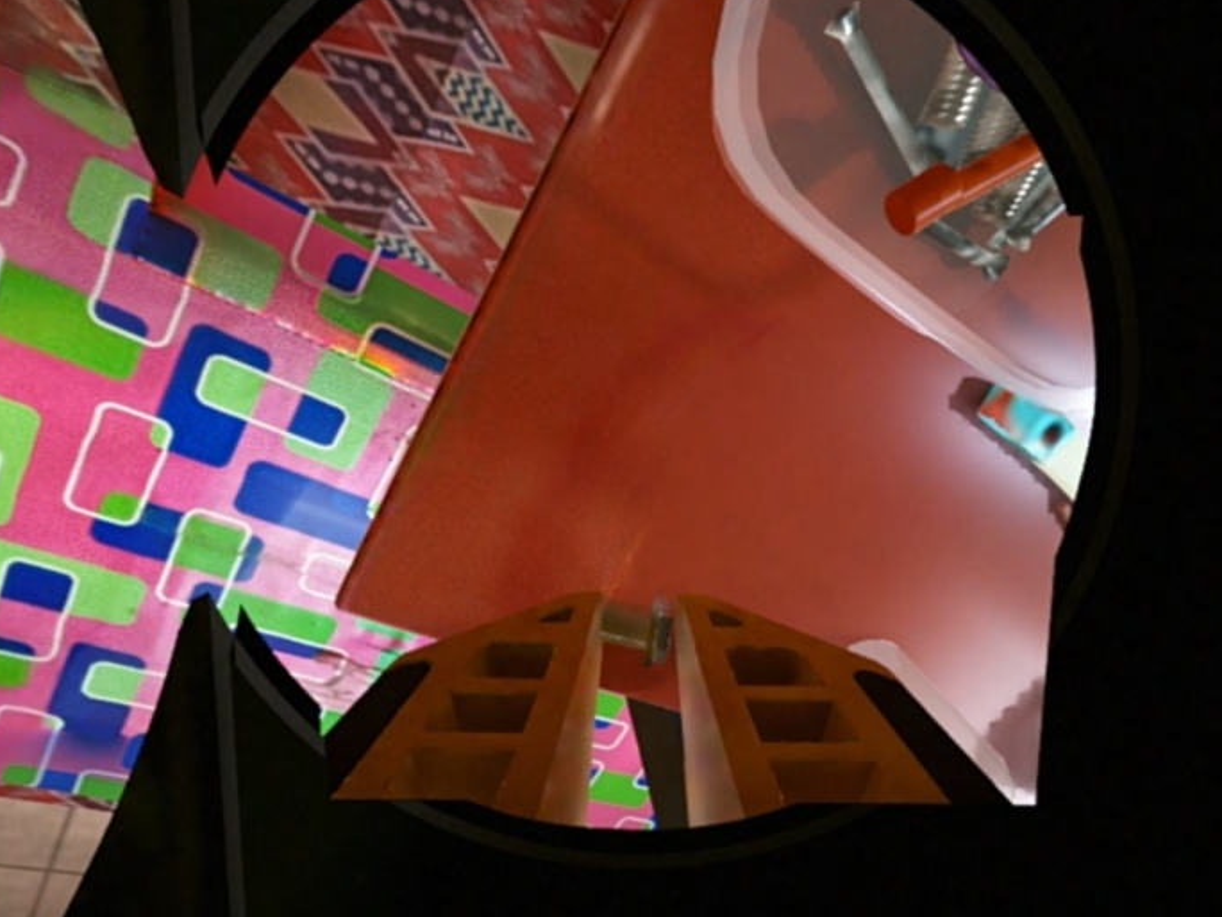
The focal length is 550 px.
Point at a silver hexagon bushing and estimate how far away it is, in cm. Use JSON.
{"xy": [627, 617], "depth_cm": 10.1}
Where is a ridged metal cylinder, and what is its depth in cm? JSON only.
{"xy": [947, 104], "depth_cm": 11.3}
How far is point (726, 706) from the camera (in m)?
0.07
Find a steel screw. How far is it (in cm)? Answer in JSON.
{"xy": [895, 117], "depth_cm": 11.8}
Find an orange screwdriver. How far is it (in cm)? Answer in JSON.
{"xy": [970, 183], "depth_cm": 11.3}
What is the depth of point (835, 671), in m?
0.07
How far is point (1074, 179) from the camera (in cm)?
1.3
